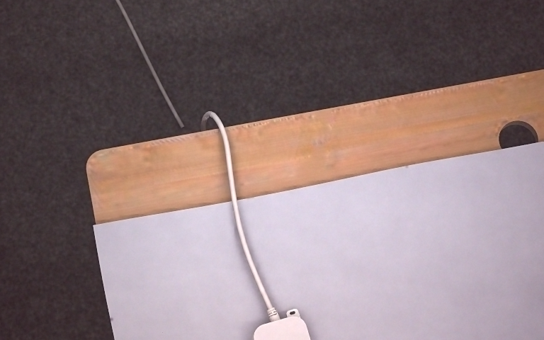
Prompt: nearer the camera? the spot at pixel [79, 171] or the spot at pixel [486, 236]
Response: The spot at pixel [486, 236]

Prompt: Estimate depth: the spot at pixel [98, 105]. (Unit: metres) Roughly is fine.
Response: About 3.0 m

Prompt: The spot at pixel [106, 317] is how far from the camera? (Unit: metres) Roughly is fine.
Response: About 2.9 m

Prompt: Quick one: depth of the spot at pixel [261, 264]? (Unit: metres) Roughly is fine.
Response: About 2.3 m

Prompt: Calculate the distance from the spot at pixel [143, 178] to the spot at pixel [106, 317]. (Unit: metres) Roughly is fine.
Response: About 0.7 m

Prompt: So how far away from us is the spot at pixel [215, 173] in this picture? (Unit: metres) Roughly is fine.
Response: About 2.3 m

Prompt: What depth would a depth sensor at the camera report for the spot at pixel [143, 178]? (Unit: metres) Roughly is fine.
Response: About 2.3 m

